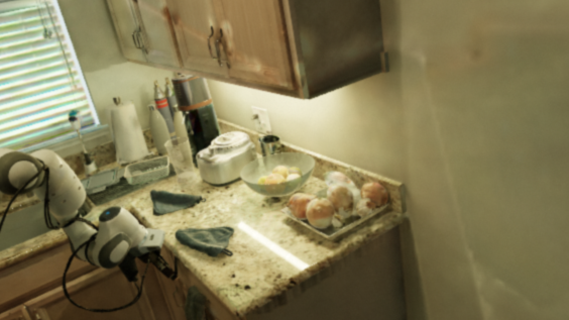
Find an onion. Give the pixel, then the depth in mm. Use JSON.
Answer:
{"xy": [342, 201], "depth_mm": 1527}

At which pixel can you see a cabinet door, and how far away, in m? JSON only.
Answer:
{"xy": [165, 40], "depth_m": 1.905}

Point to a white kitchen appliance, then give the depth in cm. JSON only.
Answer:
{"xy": [224, 164], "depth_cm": 193.6}

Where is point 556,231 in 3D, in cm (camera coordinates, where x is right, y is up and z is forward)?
(66.3, -17.4, 114.4)

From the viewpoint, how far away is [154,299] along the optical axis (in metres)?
2.18

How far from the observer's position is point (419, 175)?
1463mm

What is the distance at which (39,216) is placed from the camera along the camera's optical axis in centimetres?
226.4

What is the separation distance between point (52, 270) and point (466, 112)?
5.324ft

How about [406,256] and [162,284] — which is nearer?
[406,256]

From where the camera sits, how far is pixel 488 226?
1310 mm

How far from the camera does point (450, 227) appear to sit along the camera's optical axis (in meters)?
1.43

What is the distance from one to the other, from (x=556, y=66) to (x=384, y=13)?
49.8 cm

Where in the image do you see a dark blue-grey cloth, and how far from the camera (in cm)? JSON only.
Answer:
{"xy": [205, 243], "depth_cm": 156.9}

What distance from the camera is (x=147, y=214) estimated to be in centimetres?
188.3

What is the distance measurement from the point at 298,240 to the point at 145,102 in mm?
1425

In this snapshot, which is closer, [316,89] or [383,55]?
[316,89]

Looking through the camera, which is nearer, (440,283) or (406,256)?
(440,283)

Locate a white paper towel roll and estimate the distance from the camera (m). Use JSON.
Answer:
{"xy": [131, 146], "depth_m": 2.406}

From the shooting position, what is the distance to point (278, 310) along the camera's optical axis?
1.40 metres

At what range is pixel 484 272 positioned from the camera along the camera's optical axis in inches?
54.44

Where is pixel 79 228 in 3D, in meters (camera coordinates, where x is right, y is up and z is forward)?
(-0.619, -0.207, 1.440)

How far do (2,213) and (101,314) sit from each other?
664 mm
